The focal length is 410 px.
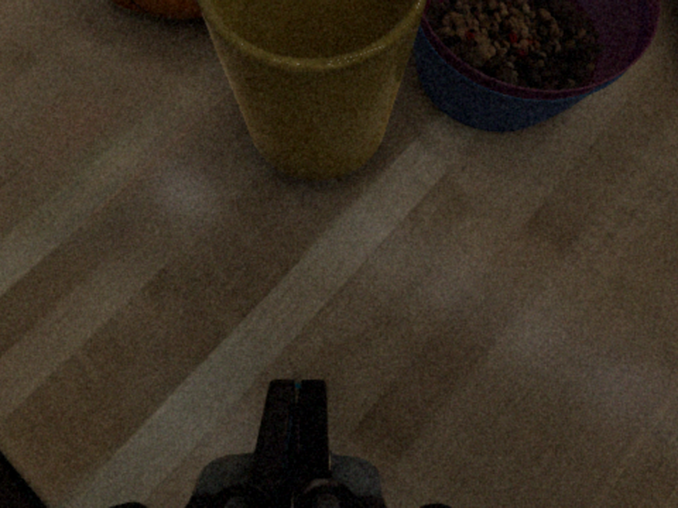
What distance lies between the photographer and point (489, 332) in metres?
0.220

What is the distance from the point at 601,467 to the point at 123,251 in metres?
0.269

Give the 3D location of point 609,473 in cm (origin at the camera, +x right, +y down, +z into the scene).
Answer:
(13.1, 10.6, 20.5)

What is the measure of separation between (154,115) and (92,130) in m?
0.038

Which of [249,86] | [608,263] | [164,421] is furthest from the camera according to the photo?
[608,263]

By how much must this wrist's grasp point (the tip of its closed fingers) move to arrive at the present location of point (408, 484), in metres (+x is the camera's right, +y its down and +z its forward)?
(0.045, 0.067, 0.079)

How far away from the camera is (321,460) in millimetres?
89

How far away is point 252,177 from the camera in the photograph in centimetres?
23.7

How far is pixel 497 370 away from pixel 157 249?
7.61 inches

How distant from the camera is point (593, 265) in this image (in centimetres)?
23.1

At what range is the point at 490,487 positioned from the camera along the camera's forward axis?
0.660 ft

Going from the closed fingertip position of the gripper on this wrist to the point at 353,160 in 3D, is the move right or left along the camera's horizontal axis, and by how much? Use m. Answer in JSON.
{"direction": "right", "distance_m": 0.020}

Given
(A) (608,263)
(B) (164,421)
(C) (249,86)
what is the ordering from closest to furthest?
(C) (249,86) < (B) (164,421) < (A) (608,263)

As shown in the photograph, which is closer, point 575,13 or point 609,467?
point 609,467

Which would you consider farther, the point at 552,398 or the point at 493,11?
the point at 493,11

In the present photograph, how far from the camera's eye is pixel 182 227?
228mm

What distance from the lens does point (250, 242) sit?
228 millimetres

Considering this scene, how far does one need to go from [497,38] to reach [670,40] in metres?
0.133

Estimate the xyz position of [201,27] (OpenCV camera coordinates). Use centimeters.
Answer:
(-8.9, -14.7, 26.2)

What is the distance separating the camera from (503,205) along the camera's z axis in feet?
0.782

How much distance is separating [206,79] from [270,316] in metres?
0.153

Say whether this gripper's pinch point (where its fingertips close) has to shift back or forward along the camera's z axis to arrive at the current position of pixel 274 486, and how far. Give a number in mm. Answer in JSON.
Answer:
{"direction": "back", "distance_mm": 38}

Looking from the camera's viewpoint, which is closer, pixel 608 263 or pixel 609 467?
pixel 609 467

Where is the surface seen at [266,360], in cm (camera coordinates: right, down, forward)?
(-3.8, 5.5, 21.2)

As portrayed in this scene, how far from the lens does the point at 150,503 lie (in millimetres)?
194

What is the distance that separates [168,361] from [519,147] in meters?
0.231

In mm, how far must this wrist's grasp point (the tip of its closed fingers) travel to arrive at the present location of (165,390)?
117
